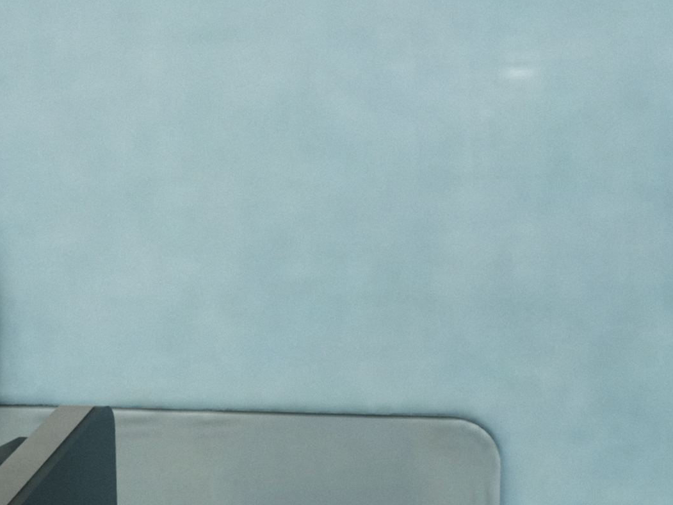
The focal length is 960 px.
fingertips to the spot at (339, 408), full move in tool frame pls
1.0 inches to the left, 2.4 inches down, 6.7 inches forward
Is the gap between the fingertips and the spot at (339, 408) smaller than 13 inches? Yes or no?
Yes
